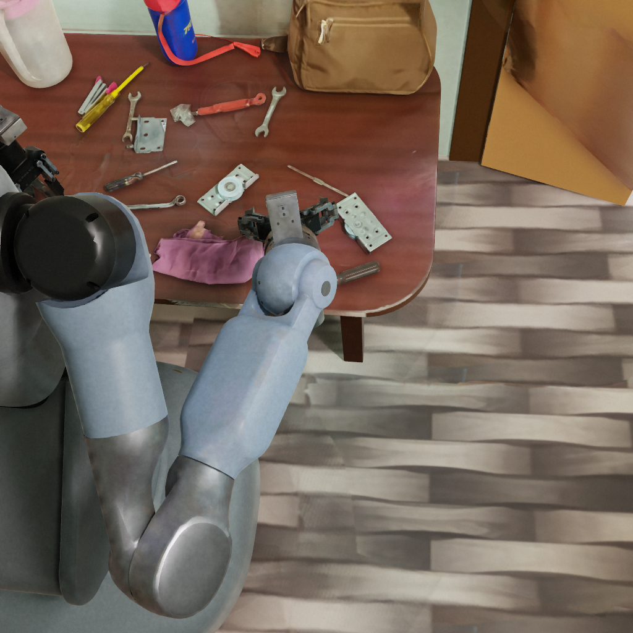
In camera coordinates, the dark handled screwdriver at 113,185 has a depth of 1.39 m.
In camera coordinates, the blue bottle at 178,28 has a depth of 1.44 m.
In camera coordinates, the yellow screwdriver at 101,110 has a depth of 1.47 m.
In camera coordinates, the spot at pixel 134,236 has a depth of 0.76 m.
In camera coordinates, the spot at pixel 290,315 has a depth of 0.88 m.
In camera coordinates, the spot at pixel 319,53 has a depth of 1.41 m.
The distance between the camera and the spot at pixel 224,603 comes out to 1.33 m.
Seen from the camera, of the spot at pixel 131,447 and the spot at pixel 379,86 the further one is the spot at pixel 379,86.
